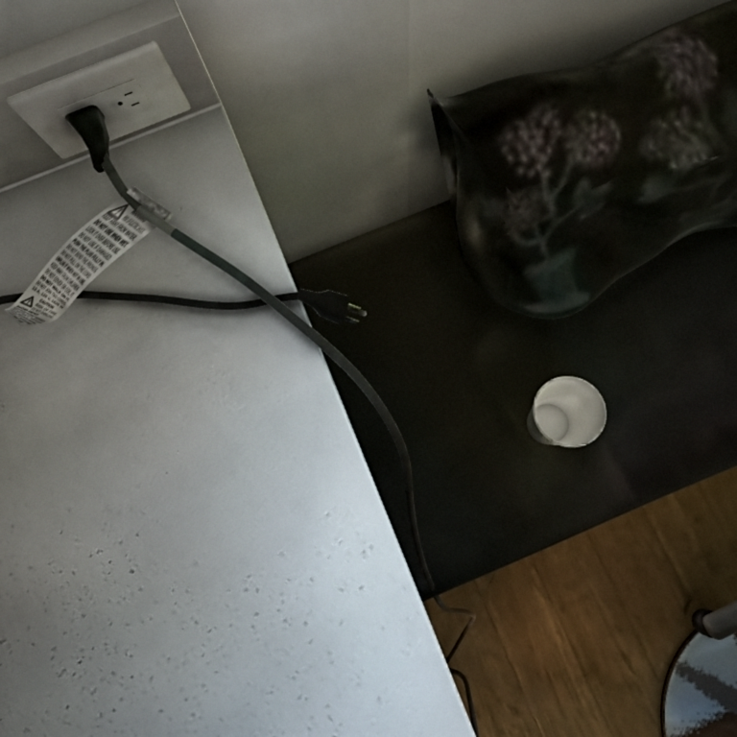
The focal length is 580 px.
Straight-line distance, the white cup @ 568,405 to the black power cord @ 98,295: 60.5 centimetres.
Weighing pixel 518,644 against pixel 405,316 for camera distance, the nearer is pixel 405,316.
The photo places the white cup @ 568,405 at a depth of 80.7 centimetres.
Measured in 3D, the distance from pixel 391,717 to pixel 405,316 is 57.3 centimetres.
As the crow flies, pixel 97,315 to pixel 380,573 is 31.7 centimetres.
From where the picture was taken, pixel 155,676 is about 43.0 centimetres away.
The depth of pixel 97,315 is 49.8 centimetres.
